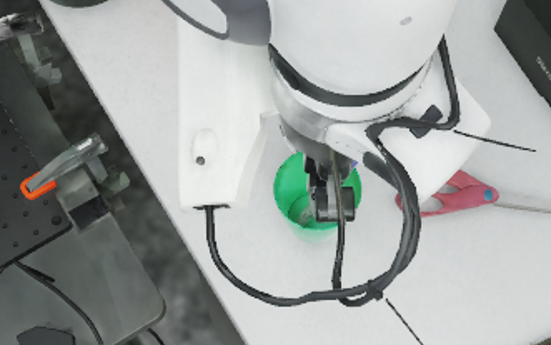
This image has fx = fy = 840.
From the camera, how far is the red scissors at pixel (468, 190) (centimetres)? No need to be exact.
It's about 81 centimetres away.

What depth would a depth sensor at the camera report for point (52, 122) (centimetres)? No need to be exact.
Depth: 97 centimetres.

Figure out whether point (152, 134) or point (476, 110) is nearer the camera.
That would be point (476, 110).

Tell me if point (222, 284) is nearer to the camera than 30 centimetres. (yes/no)
No

What's the z-distance of point (273, 207) from the camera (centimetres)? No need to be exact.
About 81 centimetres.

